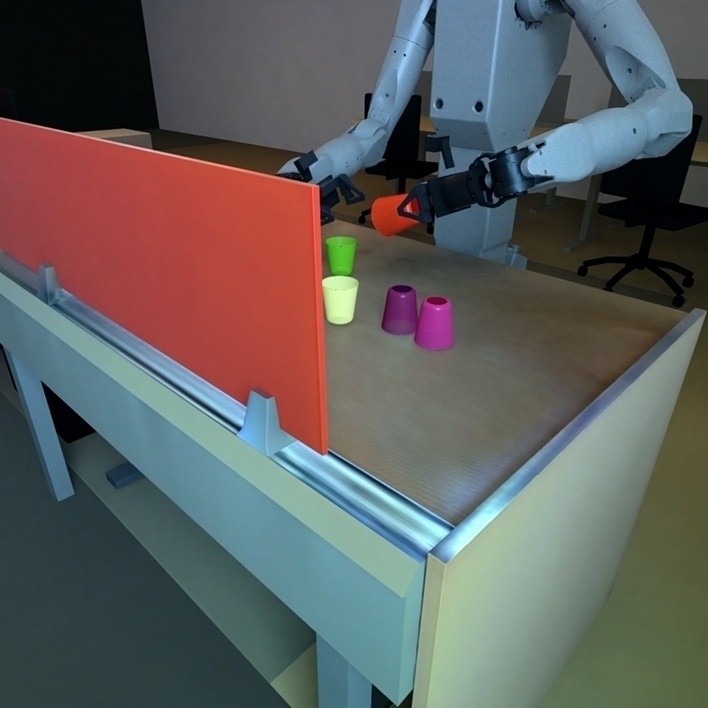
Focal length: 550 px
[request] closer one? the green plastic cup seen at (346, 252) / the pink plastic cup seen at (437, 310)
Answer in a sentence.
[reply] Between the green plastic cup seen at (346, 252) and the pink plastic cup seen at (437, 310), the lens is nearest to the pink plastic cup.
[request] hey which is further back, point (461, 25) or the yellow plastic cup seen at (334, 295)
Answer in a sentence.
[reply] Seen from the camera, of point (461, 25) and the yellow plastic cup seen at (334, 295) the further one is point (461, 25).
[request] Looking at this photo, what's the depth of the red plastic cup seen at (389, 223)? Answer in a sentence.
[reply] The z-distance from the camera to the red plastic cup seen at (389, 223) is 1.05 m.
[request] Give an estimate of the distance between the red plastic cup seen at (389, 223) and the purple plastic cup seen at (397, 310). Answer in a sentence.
[reply] The red plastic cup seen at (389, 223) and the purple plastic cup seen at (397, 310) sit about 0.17 m from each other.
[request] I'm trying to tell which is farther from the camera, point (422, 61) or point (385, 361). Answer in a sentence.
[reply] In terms of distance to the camera, between point (422, 61) and point (385, 361) the larger belongs to point (422, 61).
[request] What depth would a depth sensor at the camera report for point (431, 429)? Answer in a sentence.
[reply] From the viewpoint of this photo, point (431, 429) is 0.83 m away.
[request] What depth does the camera see the purple plastic cup seen at (397, 310) at? Answer in a sentence.
[reply] From the lens, the purple plastic cup seen at (397, 310) is about 1.09 m away.
[request] How far off is point (502, 59) from whoever took this picture? Answer in a sentence.
[reply] Point (502, 59) is at a depth of 1.33 m.
